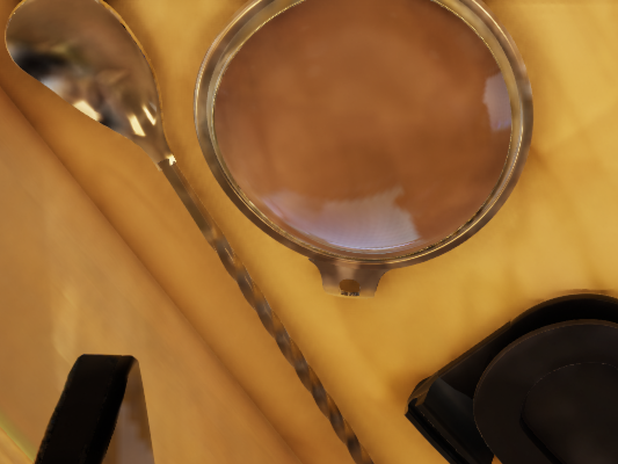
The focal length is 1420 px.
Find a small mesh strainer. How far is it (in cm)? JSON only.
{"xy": [445, 113], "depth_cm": 30.7}
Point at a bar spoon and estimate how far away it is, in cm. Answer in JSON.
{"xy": [73, 58], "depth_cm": 31.9}
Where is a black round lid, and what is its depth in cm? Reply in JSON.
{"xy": [581, 414], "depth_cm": 36.1}
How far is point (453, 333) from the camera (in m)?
0.362
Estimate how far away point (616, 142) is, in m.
0.330
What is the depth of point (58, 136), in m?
0.334
